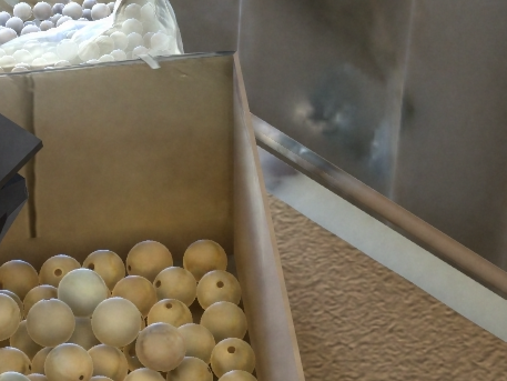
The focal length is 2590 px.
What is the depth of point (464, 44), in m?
1.670
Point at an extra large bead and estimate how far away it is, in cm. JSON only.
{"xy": [69, 361], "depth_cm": 154.0}
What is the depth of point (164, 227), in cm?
165.1
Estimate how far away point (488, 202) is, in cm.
176.3
